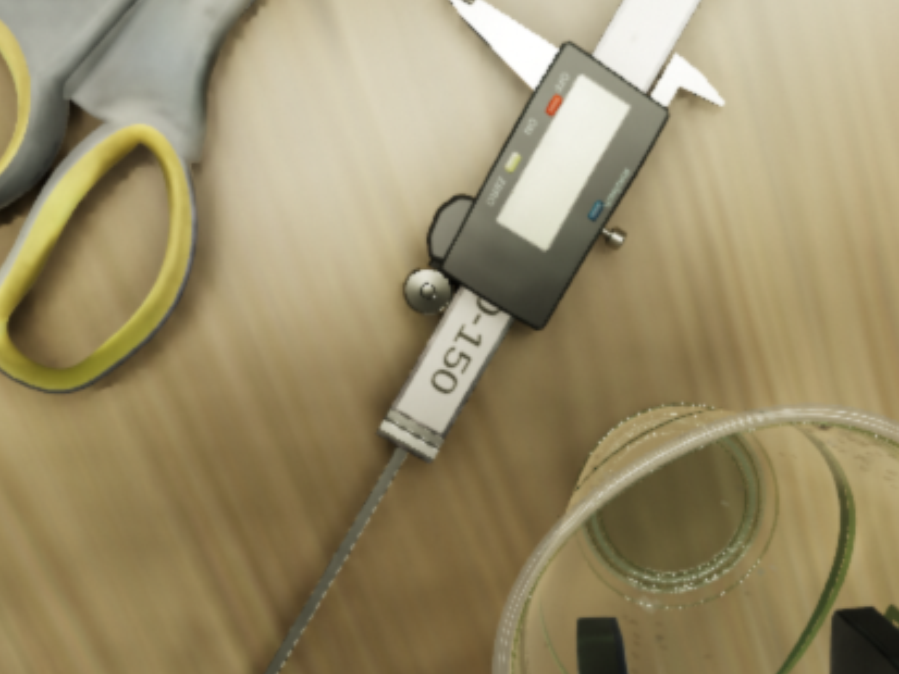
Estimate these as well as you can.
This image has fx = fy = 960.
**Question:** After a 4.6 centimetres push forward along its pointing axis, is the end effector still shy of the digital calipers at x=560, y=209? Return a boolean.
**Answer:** true

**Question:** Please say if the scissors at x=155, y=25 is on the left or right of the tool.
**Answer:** I'm going with left.

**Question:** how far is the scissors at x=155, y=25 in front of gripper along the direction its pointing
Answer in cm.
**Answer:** About 8.5 centimetres.

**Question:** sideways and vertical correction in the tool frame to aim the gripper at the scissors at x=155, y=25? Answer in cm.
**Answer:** You'd move 11.5 centimetres left and 11.8 centimetres up.

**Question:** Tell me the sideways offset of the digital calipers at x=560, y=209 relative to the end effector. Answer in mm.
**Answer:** For the digital calipers at x=560, y=209: 24 millimetres left.

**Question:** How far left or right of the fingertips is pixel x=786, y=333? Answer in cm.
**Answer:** Estimate: 3.6 centimetres right.

